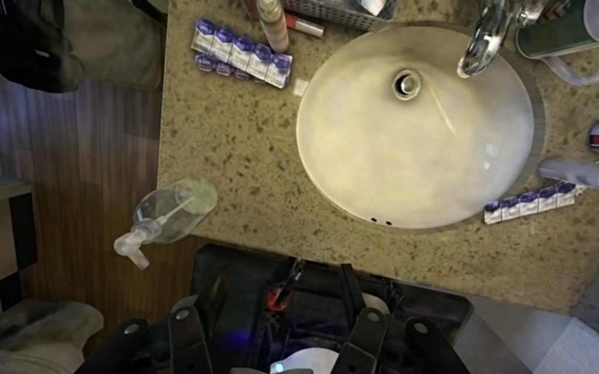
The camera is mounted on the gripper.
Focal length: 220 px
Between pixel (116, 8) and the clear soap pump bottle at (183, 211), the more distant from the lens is pixel (116, 8).
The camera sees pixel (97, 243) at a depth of 1394 mm.
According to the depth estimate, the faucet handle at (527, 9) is 221 mm from the camera.
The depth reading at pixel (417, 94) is 498 mm.
